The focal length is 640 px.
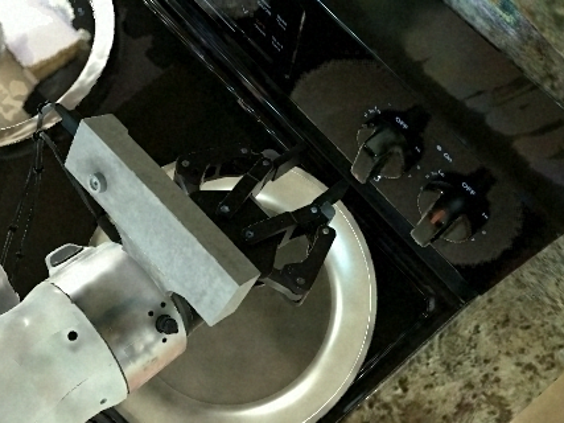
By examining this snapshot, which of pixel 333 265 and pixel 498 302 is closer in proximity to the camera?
pixel 333 265

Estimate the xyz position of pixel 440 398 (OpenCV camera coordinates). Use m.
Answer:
(0.182, 0.215, 0.737)

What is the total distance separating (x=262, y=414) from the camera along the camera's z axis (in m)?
0.663

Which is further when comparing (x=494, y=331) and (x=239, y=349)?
(x=494, y=331)

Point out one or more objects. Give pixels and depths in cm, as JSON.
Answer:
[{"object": "stove knob", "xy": [383, 148], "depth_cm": 50.0}]

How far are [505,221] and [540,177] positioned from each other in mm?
44

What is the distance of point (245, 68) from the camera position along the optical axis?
2.519ft

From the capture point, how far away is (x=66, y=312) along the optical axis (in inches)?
13.97

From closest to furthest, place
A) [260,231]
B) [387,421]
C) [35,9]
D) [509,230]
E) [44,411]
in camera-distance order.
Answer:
1. [44,411]
2. [260,231]
3. [509,230]
4. [387,421]
5. [35,9]

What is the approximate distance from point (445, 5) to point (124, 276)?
31.9cm

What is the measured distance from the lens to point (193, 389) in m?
0.681

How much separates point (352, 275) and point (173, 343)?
0.334m

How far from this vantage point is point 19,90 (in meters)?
0.792

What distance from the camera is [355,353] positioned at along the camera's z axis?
25.47 inches

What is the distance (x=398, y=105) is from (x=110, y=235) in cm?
23.7

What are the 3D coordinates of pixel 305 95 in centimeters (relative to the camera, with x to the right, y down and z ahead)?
(2.2, -10.7, 59.3)

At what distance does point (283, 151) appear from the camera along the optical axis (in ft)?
2.534

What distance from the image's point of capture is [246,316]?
27.50 inches
